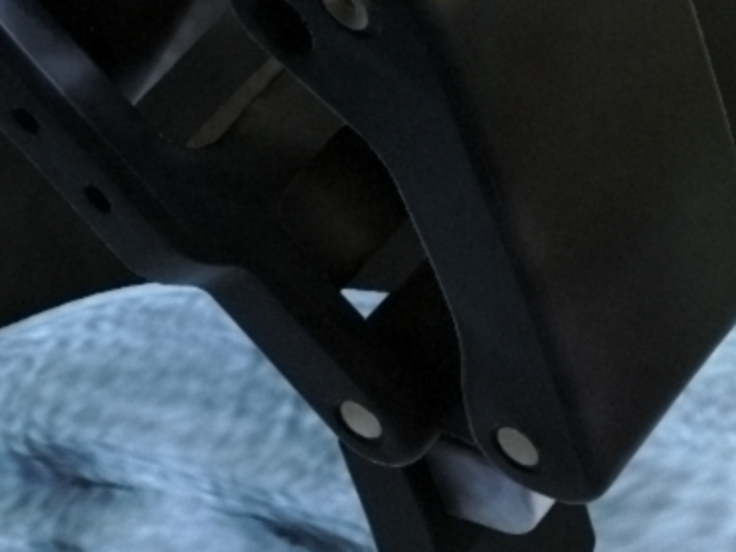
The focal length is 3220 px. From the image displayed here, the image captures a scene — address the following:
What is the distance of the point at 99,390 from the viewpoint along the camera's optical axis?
494mm

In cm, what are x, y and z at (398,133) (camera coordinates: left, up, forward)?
(-0.2, 1.1, 24.1)

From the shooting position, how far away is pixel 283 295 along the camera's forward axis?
27.0 centimetres

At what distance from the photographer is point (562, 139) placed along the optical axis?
0.243 meters

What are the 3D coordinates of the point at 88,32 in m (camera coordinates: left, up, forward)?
(0.023, 0.020, 0.266)

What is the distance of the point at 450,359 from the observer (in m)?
0.271

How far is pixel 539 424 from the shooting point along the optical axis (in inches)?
10.17

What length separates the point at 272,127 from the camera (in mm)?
272

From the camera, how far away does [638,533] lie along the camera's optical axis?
457 mm

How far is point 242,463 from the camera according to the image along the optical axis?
48.2 centimetres

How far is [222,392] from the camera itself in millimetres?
502

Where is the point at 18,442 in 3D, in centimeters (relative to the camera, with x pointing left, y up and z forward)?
(5.3, -2.5, 48.5)
